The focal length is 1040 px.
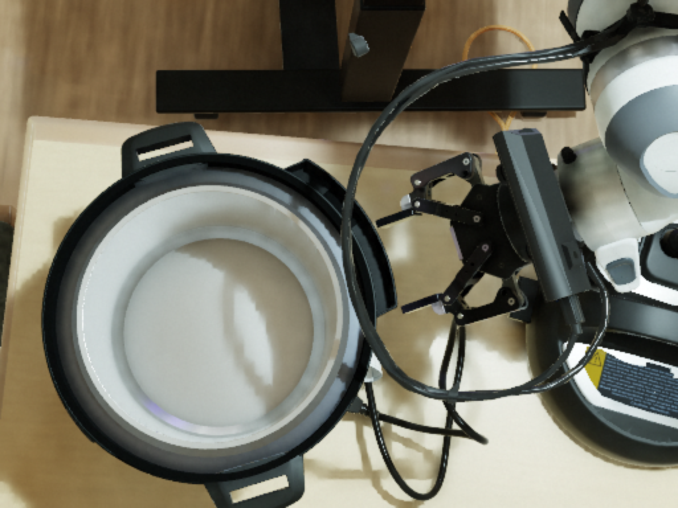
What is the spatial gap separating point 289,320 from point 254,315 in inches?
1.33

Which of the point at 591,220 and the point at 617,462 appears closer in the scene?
the point at 591,220

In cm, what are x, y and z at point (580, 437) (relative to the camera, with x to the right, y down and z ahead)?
(24.8, 18.8, 106.2)

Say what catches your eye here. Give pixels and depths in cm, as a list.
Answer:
- black power cord (371, 373): 104.1 cm
- pot (242, 306): 100.7 cm

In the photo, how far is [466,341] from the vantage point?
3.567 ft

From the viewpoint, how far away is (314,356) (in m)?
1.000

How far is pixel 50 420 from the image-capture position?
1.048 meters

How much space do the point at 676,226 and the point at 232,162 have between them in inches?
18.87

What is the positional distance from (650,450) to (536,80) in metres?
0.951

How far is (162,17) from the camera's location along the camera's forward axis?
1883mm

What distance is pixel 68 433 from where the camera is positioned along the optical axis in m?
1.047

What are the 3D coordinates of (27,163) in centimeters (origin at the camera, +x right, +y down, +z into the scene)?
(-32.7, -9.5, 108.6)

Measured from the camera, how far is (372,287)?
858 mm

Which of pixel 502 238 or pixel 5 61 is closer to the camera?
pixel 502 238

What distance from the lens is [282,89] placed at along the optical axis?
5.941ft

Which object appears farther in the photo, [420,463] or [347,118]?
[347,118]

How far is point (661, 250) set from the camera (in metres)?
1.054

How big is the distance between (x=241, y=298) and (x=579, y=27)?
0.416 m
